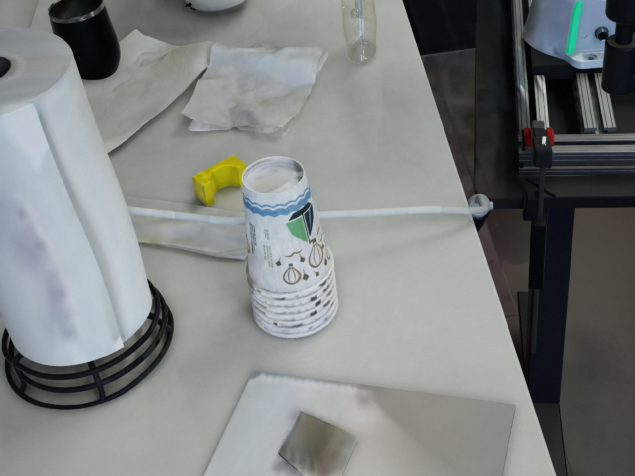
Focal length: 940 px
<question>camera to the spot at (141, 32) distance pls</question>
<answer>148.4 centimetres.</answer>
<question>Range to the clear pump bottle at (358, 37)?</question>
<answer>130.7 centimetres.</answer>
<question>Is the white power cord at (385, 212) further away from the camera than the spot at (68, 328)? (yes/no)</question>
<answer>Yes.</answer>
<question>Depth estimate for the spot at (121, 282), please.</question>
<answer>85.5 centimetres.</answer>
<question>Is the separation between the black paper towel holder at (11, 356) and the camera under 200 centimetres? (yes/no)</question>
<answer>Yes.</answer>
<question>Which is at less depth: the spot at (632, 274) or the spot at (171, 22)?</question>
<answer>The spot at (171, 22).</answer>
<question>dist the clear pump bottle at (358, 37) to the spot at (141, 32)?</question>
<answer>38.1 centimetres.</answer>
